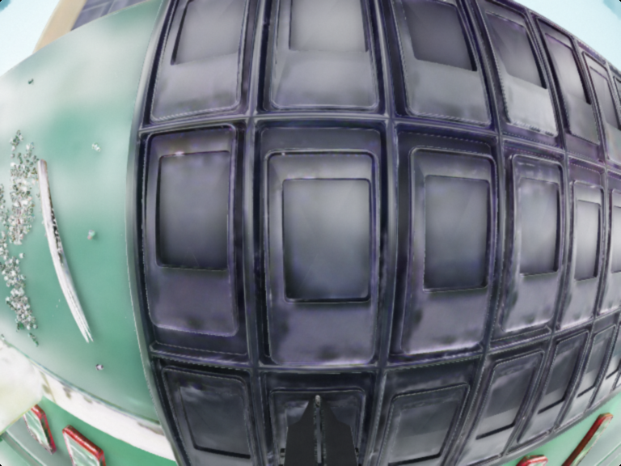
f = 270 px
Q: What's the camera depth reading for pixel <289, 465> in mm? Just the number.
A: 75
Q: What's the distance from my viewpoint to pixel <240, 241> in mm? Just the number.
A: 133
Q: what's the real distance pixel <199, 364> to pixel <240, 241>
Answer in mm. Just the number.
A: 77
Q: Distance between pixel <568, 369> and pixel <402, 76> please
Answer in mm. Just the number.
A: 277
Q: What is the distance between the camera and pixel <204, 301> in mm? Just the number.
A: 129
